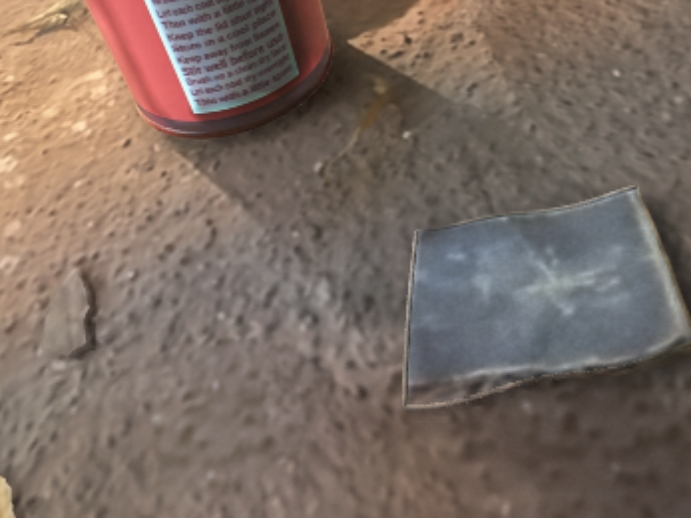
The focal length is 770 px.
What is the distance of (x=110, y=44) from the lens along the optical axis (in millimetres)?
296

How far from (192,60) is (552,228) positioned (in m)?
0.14

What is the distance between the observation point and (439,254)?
9.74 inches

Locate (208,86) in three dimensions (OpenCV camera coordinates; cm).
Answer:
(-5.2, -6.5, 29.3)

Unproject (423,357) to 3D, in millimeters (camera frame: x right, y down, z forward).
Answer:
(23, 29, 226)

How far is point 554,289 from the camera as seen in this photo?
0.755 ft

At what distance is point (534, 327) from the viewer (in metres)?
0.22

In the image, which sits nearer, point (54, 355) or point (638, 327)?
point (638, 327)

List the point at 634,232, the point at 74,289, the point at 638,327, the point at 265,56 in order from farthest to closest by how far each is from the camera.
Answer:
the point at 265,56 → the point at 74,289 → the point at 634,232 → the point at 638,327

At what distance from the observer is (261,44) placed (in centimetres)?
28.7

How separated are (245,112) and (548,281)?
13.9cm

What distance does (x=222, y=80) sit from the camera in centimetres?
29.1

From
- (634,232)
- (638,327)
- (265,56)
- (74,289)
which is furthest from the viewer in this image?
(265,56)

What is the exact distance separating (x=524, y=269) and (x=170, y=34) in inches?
5.83

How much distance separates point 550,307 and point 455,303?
28 millimetres

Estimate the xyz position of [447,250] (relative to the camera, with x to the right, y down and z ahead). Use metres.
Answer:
(0.032, -0.003, 0.248)

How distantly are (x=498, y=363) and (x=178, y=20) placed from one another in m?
0.16

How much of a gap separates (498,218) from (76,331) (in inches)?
5.72

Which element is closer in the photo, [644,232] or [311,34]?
[644,232]

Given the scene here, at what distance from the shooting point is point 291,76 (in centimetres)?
30.5

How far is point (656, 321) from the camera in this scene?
0.21 metres

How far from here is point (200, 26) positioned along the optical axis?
0.27 m

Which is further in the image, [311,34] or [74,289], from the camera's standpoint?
[311,34]
